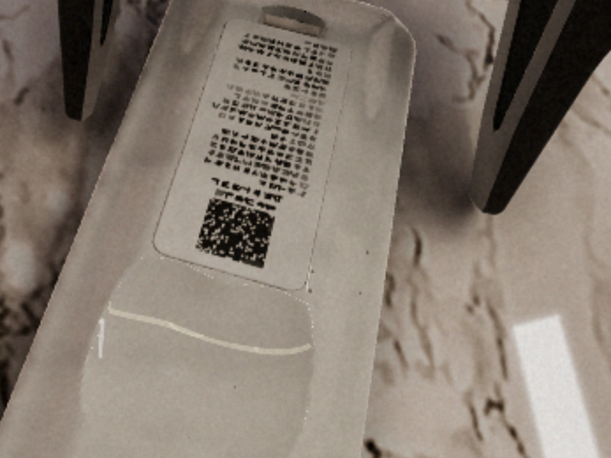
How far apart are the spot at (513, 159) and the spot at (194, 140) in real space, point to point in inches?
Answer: Approx. 2.2 in.
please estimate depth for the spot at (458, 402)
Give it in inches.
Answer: Approx. 7.0 in.
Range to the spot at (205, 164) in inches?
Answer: Approx. 6.4 in.
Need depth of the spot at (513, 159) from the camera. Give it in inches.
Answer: Approx. 7.2 in.
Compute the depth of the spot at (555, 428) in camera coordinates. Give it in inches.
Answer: Approx. 7.0 in.
